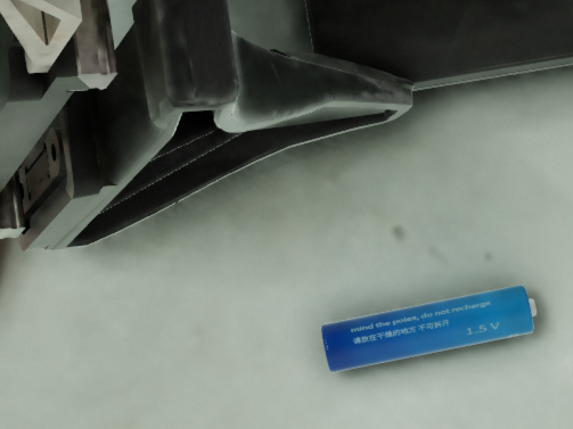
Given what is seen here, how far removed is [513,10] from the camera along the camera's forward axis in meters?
0.46

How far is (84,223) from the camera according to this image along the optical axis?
1.393 feet

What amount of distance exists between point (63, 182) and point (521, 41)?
10.8 cm

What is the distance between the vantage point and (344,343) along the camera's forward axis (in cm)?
45.7

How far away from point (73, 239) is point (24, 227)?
0.02m

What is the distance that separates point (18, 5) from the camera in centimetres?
32.5

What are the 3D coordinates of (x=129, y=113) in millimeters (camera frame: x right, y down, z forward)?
(-27, -17, 383)

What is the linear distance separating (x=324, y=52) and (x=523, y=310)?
67mm

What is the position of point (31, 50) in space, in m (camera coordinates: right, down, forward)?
(-0.039, -0.025, 0.344)

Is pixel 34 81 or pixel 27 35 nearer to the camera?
pixel 27 35

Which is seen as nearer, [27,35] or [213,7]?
[27,35]

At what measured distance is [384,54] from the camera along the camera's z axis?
18.31 inches

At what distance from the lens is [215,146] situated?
0.43 m

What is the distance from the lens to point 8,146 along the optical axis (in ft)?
1.28

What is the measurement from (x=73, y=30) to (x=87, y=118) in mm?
65

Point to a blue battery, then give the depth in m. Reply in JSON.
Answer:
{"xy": [406, 332], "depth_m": 0.457}

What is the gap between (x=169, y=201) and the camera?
1.480ft

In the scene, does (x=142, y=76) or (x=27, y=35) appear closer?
(x=27, y=35)
